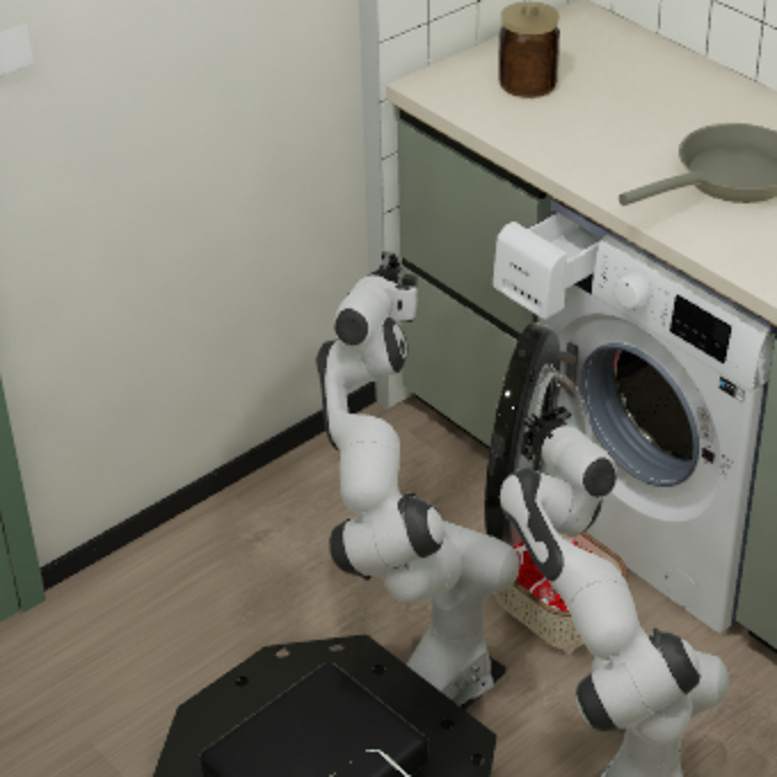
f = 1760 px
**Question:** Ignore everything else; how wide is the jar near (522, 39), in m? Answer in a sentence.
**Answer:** I'd estimate 0.13 m.

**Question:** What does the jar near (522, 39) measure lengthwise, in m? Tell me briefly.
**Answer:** Maybe 0.21 m.

